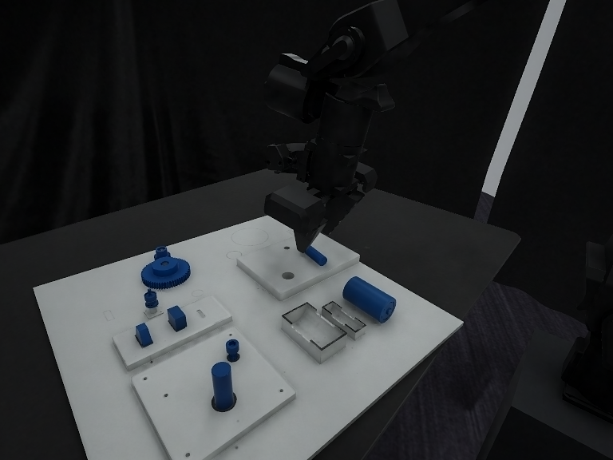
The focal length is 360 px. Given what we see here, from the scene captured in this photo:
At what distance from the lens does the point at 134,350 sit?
1.187 ft

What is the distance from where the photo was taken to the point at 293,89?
1.329 ft

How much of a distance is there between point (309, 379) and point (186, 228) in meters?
0.380

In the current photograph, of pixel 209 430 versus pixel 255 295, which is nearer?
pixel 209 430

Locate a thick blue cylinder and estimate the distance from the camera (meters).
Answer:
[381,305], 0.411 meters

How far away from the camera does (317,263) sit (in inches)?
20.04

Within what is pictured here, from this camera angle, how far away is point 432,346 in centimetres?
39.7

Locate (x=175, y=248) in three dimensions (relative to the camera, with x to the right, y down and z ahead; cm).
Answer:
(-20.4, 2.9, 55.5)

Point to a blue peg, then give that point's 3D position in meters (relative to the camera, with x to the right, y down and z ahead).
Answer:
(224, 381), at (-0.067, 0.124, 0.294)

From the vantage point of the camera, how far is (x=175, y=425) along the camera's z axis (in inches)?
11.59

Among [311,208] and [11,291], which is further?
[11,291]

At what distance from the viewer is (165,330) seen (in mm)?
389

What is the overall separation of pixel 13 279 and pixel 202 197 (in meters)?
0.350

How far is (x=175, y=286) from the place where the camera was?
47.2 cm

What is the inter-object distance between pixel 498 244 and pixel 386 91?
1.279 feet

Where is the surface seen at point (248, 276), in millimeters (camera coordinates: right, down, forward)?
(-81, 65, 498)

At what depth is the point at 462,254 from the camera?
0.589 m

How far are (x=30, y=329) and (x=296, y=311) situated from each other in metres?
0.299

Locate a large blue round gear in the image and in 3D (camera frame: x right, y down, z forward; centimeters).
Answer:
(179, 271), at (-17.3, 5.6, 48.6)

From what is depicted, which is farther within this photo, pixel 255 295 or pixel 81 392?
pixel 255 295
